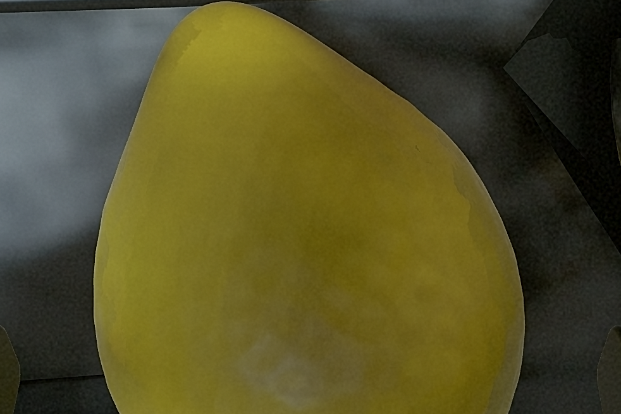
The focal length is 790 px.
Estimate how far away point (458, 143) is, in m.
0.144
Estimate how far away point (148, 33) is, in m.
0.134
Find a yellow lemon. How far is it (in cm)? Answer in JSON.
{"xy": [344, 362], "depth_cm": 8.9}
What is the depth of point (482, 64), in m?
0.136
